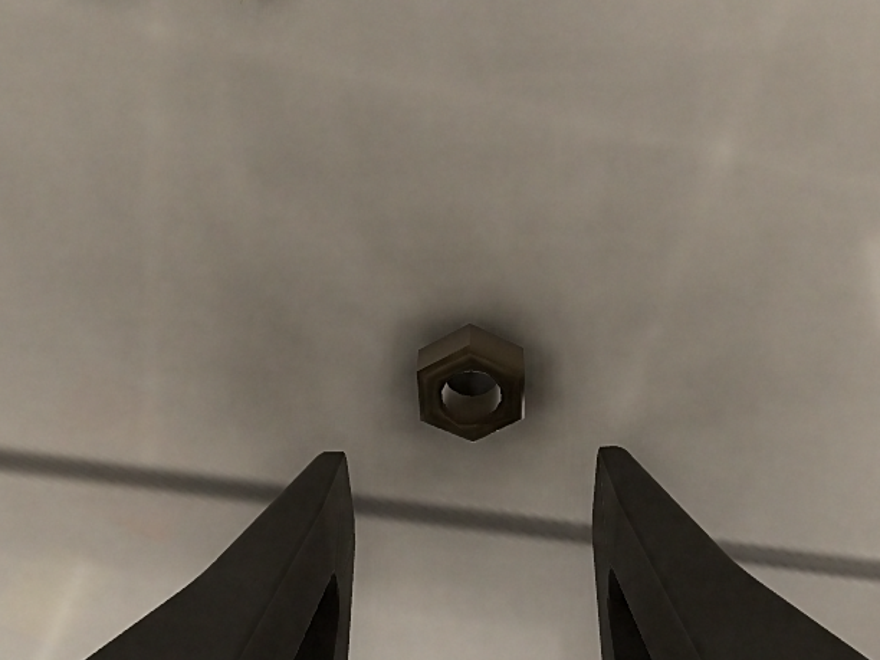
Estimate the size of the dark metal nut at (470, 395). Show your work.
True span ≈ 1.5 cm
Edges: (470, 323), (470, 441)
Span in pixels = 441 - 323 = 118 px
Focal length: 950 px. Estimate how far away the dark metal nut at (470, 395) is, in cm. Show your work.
Depth = focal length · true span / span in pixels = 950 · 1.5 / 118 = 12.1 cm
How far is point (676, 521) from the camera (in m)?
0.090
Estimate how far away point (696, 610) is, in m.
0.074
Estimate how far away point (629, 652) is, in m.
0.103
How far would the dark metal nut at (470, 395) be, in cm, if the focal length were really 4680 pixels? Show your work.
Depth = focal length · true span / span in pixels = 4680 · 1.5 / 118 = 59.5 cm
